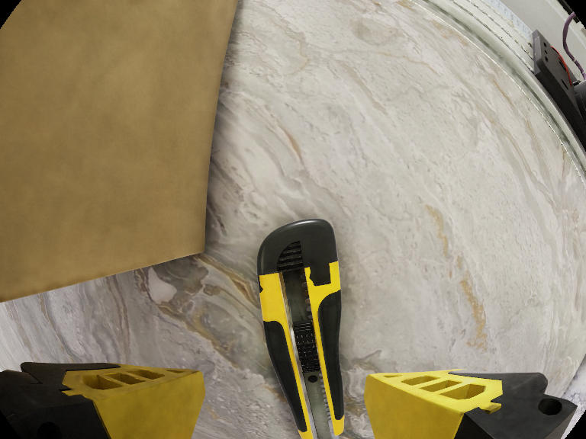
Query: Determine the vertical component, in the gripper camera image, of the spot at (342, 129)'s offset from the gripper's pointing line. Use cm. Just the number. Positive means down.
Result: -12.1
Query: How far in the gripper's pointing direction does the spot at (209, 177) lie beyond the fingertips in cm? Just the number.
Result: 3.7
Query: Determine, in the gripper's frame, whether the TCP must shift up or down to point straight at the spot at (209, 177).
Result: up
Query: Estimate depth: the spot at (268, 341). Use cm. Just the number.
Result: 10.8
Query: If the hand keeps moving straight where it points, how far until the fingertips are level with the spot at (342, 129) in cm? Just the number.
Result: 3.5
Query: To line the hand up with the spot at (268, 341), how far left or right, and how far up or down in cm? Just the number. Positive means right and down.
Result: -0.8, -1.0
